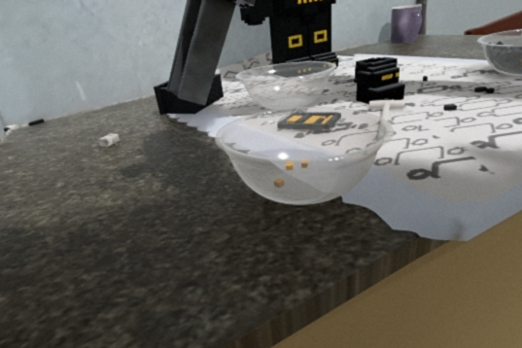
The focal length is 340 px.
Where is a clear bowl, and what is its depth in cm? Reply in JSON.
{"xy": [251, 145], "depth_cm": 35.3}
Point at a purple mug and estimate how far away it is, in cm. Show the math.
Position in the image: (402, 20)
Edges: (390, 23), (420, 23)
Size in pixels = 420 - 390 = 30 px
Physical size ≈ 8.2 cm
Depth = focal length · physical size / size in pixels = 340 · 8.2 / 30 = 92.9 cm
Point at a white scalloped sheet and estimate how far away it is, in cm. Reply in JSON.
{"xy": [398, 194], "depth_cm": 28.7}
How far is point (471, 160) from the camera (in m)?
0.321
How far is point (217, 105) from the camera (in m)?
0.617
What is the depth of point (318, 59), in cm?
73.8
